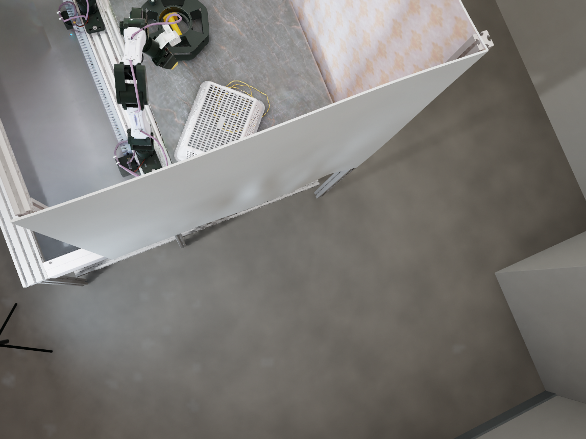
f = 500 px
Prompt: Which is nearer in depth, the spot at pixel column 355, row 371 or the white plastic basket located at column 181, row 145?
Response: the white plastic basket located at column 181, row 145

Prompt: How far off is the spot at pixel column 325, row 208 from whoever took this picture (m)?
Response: about 2.81 metres

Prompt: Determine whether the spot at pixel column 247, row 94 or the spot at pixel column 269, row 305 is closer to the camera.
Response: the spot at pixel column 247, row 94

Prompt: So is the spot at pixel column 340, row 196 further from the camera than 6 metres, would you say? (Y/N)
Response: N

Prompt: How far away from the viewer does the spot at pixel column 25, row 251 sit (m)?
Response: about 1.80 metres

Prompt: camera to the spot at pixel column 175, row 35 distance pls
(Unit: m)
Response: about 1.75 metres

